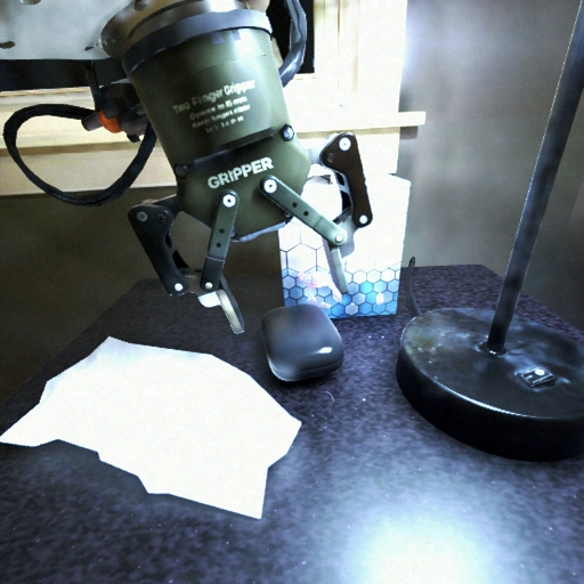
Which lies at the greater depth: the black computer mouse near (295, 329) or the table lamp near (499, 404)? The black computer mouse is deeper.
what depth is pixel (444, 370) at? Looks like 7.6 inches.
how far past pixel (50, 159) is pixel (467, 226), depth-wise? Depth difference is 2.8 inches.
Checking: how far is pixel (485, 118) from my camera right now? About 17.7 inches.
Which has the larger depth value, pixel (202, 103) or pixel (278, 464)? Pixel (278, 464) lies farther out.
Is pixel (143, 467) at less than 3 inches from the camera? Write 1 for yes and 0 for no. 0
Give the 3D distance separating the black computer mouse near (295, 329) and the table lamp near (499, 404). Estimated: 5.3 inches.
